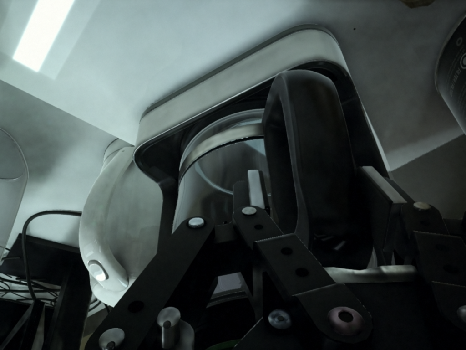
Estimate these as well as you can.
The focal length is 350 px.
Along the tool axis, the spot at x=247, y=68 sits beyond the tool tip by 0.129 meters.
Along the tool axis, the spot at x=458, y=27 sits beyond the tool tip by 0.144 meters.
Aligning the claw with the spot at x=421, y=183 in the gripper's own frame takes 0.205 meters right and 0.120 meters down.
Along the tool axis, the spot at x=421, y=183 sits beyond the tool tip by 0.256 meters.
